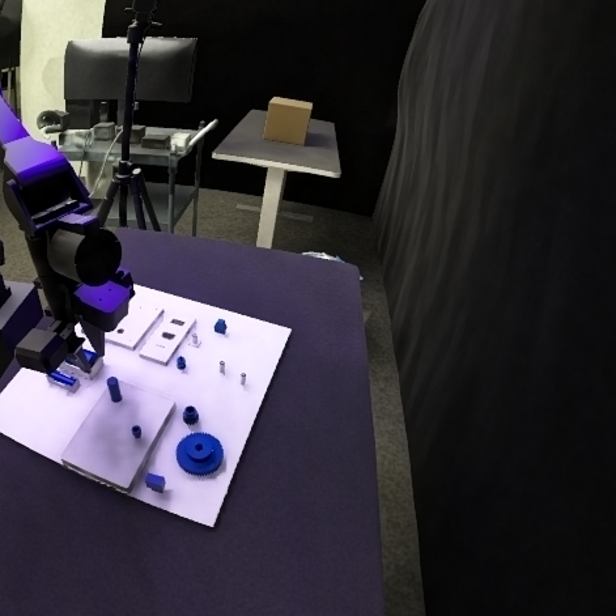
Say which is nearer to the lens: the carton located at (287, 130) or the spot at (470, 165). The spot at (470, 165).
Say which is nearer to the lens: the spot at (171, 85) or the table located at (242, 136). The spot at (171, 85).
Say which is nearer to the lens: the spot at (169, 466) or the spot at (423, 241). The spot at (169, 466).
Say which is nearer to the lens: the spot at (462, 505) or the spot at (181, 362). The spot at (181, 362).
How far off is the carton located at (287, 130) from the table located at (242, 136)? Approx. 0.23 metres.
